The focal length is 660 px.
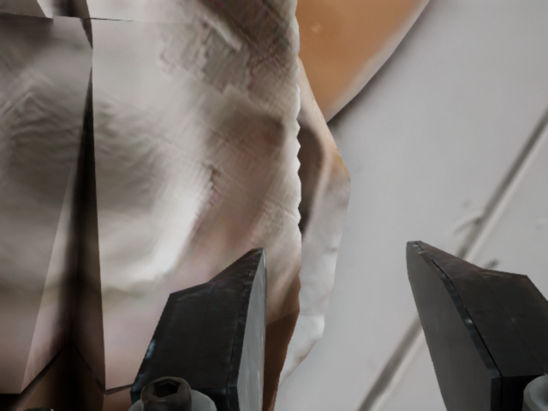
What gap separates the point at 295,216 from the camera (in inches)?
5.94

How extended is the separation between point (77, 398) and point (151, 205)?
48 mm

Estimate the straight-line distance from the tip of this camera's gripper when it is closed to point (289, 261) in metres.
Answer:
0.021

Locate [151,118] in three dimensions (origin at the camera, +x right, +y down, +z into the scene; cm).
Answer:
(-2.1, -1.5, 11.4)

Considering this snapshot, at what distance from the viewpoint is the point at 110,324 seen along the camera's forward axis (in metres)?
0.118

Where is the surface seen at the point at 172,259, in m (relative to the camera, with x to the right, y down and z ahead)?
(-0.019, 0.010, 0.124)

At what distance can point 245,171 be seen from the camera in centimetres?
13.5

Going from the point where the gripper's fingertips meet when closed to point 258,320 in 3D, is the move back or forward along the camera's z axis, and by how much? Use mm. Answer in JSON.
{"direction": "back", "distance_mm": 26}

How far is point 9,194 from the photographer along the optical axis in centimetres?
11.1

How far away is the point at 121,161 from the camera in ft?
0.369

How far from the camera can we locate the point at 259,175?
0.453 ft

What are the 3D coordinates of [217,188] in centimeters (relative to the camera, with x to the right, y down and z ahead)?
(-1.1, -0.3, 12.9)

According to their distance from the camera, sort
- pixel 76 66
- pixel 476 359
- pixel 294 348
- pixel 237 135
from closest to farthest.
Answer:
pixel 476 359, pixel 76 66, pixel 237 135, pixel 294 348

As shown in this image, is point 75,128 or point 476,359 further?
point 75,128

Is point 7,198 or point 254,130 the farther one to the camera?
point 254,130

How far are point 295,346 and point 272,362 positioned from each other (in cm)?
2.0

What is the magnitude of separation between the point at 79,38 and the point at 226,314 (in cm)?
5.2

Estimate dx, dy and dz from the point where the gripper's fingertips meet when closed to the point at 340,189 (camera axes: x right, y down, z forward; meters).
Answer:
(0.005, -0.015, 0.037)

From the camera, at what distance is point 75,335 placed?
0.435 ft

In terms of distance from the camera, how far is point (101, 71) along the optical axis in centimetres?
10.8

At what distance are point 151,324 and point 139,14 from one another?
5.6 cm

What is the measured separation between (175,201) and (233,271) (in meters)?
0.019

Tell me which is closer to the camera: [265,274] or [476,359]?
[476,359]

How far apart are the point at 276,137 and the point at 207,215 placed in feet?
0.080

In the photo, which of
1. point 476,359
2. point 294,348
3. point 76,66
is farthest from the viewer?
point 294,348

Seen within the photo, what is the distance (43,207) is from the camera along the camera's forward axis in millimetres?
111

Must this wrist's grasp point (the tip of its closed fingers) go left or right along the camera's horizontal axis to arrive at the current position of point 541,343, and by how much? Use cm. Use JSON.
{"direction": "right", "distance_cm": 2.0}
